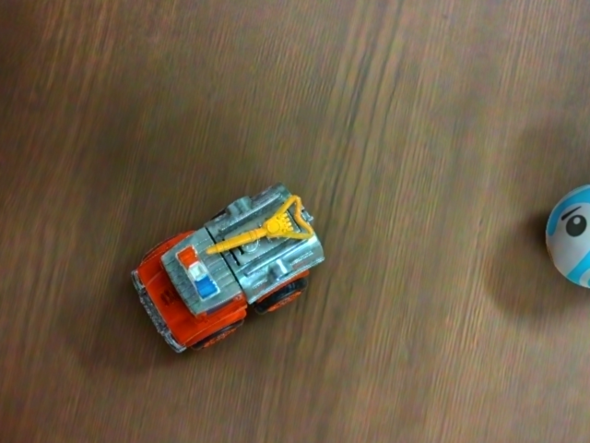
Measured from the camera, the surface at (286, 238) is 75 cm away.
Looking through the camera, the surface at (526, 432) is about 80 cm away.
The surface at (411, 440) lies at roughly 80 cm from the camera.
The distance between the lens and the surface at (56, 249) is 81 cm.
The camera sees the surface at (66, 413) at a depth of 79 cm.
The depth of the surface at (20, 111) is 83 cm.
The straight-line distance between the surface at (411, 440) and the surface at (286, 238) is 14 cm.
